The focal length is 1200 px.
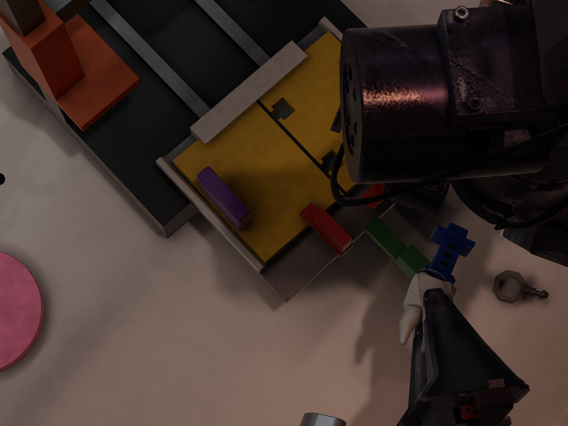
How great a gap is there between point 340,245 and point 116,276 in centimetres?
16.6

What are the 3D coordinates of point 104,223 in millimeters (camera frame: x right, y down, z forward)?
(-123, 7, 819)

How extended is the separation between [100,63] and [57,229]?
0.130m

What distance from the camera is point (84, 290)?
2.645 ft

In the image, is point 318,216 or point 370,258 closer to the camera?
point 318,216

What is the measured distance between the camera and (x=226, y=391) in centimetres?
78.8

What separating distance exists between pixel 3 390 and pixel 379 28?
0.433 m

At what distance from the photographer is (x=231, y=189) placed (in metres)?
0.767

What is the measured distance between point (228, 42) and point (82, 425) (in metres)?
0.273

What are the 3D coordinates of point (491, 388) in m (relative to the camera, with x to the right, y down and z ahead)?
(0.100, 0.085, 0.581)

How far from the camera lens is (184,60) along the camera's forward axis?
0.814 m

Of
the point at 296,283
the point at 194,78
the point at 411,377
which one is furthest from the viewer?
the point at 194,78

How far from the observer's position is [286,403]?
78.7 centimetres

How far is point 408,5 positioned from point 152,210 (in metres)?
0.242

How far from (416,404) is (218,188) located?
7.76 inches

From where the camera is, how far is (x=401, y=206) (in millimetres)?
823

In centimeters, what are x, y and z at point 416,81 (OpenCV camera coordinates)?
(4.9, -4.9, 44.8)

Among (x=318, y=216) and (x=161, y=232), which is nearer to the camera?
(x=318, y=216)

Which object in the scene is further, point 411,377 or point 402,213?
point 402,213

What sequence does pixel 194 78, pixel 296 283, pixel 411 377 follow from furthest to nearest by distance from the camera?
pixel 194 78 → pixel 296 283 → pixel 411 377

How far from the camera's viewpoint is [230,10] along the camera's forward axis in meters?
0.825

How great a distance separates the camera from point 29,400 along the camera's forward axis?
786 mm

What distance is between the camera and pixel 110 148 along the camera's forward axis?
797 mm
